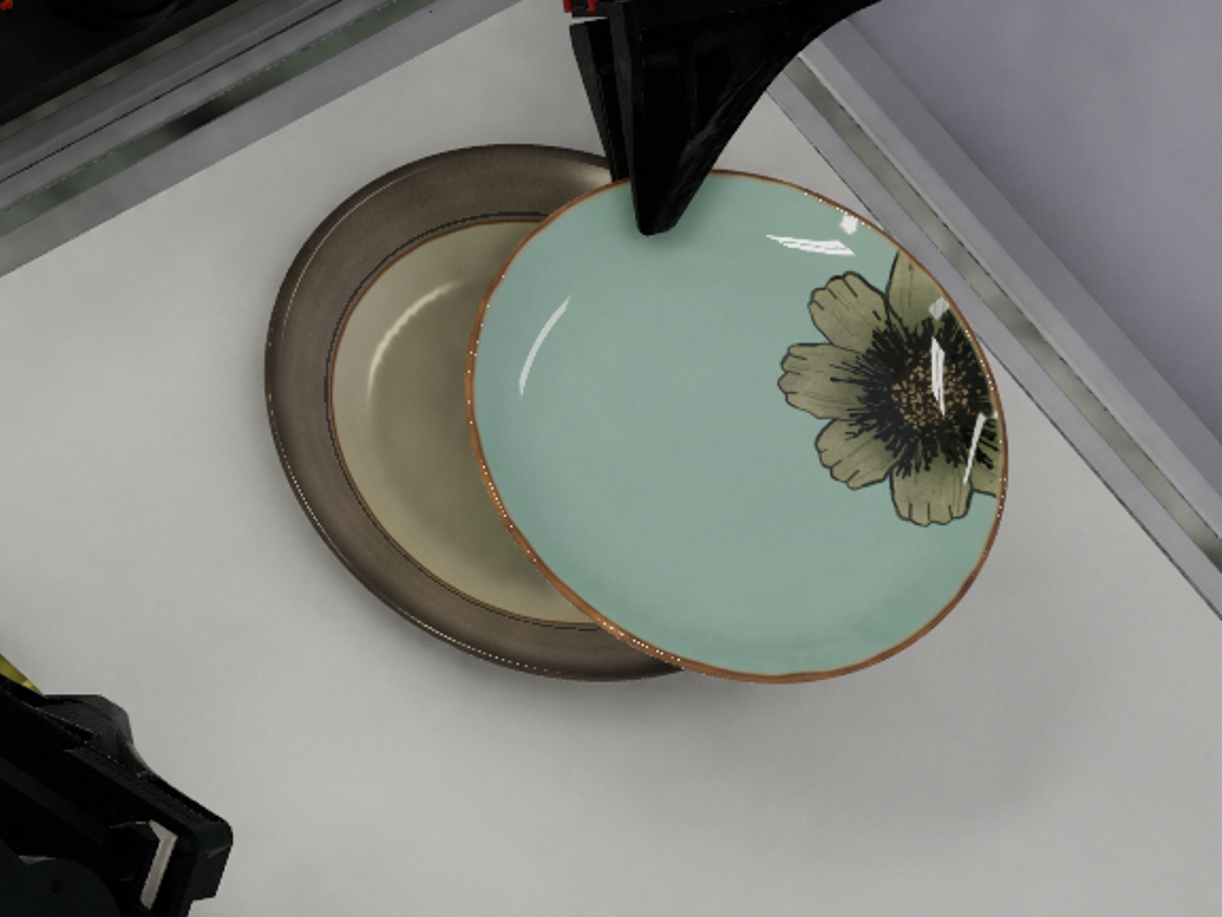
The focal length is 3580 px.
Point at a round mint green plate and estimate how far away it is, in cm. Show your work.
Location: (750, 346)
Edges: (537, 226), (935, 624)
Apparent size = sqrt((935 - 537)**2 + (624 - 226)**2) = 563 px
True size ~ 19.8 cm
Distance = focal length * true size / apparent size = 3580 * 19.8 / 563 = 125.9 cm
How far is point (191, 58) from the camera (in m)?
1.399
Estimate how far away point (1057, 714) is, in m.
1.363
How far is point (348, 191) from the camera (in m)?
1.387
